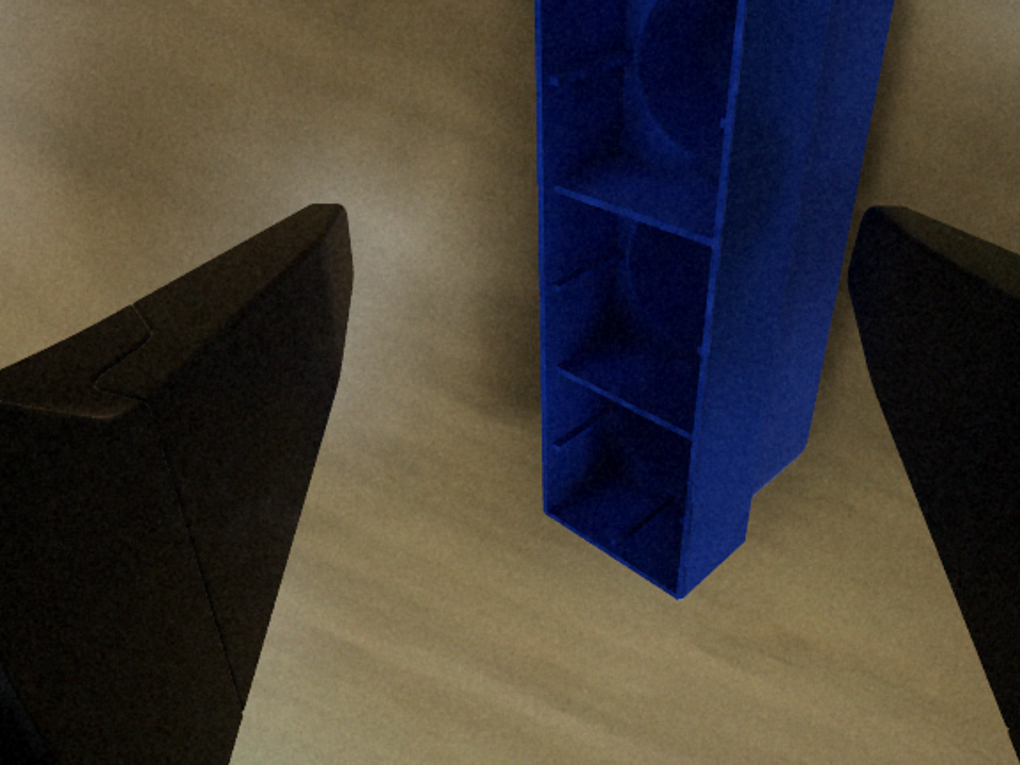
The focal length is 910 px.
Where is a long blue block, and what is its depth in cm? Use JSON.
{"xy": [680, 162], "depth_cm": 13.3}
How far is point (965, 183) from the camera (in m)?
0.148
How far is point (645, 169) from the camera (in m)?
0.135
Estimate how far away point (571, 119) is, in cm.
12.9
